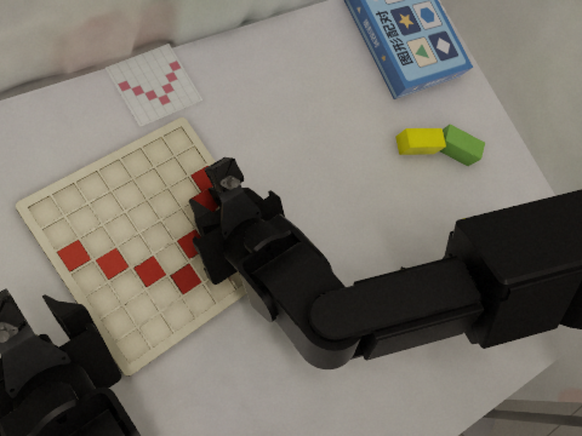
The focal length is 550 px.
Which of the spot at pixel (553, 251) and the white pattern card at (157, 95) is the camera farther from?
The white pattern card at (157, 95)
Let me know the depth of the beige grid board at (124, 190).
62.9 centimeters
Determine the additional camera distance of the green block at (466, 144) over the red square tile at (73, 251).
20.3 centimeters
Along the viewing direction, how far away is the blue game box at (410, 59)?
79.4 centimeters
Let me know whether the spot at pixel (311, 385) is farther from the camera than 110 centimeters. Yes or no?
No
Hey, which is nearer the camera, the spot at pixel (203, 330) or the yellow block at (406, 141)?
The spot at pixel (203, 330)
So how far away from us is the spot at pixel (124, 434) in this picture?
36.3 centimeters
